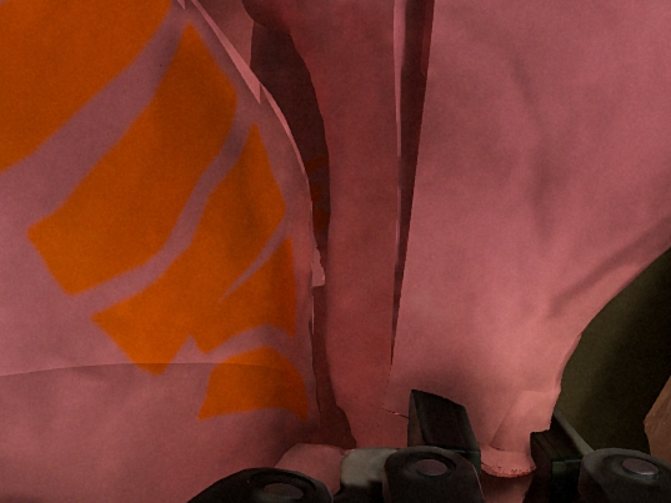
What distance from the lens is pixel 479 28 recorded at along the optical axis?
0.447ft

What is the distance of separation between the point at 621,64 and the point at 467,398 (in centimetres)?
5.2

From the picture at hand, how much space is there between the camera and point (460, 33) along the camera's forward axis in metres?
0.137

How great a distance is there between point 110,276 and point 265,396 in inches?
1.39

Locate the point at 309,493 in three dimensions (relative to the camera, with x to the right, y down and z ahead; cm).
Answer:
(-0.3, 2.9, 11.9)

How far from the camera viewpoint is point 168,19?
14.6 cm

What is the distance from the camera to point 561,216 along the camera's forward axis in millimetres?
143

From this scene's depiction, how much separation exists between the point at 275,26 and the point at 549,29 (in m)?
0.058

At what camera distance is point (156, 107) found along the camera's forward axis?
0.152 metres

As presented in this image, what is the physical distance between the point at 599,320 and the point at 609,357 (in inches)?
0.68

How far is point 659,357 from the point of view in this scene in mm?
423

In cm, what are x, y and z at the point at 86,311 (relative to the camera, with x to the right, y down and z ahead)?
(-4.1, 1.0, 16.6)

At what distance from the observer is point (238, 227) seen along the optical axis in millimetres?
163

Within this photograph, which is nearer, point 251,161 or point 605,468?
point 605,468

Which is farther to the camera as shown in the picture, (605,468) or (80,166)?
(80,166)

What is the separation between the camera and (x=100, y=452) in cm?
17.2

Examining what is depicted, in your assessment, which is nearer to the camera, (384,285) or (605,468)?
(605,468)

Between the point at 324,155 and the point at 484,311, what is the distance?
0.071 metres

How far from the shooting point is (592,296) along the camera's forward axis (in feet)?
0.477

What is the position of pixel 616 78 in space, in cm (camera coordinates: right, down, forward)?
(3.8, -2.3, 13.7)

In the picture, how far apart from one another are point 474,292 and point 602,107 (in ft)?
0.103
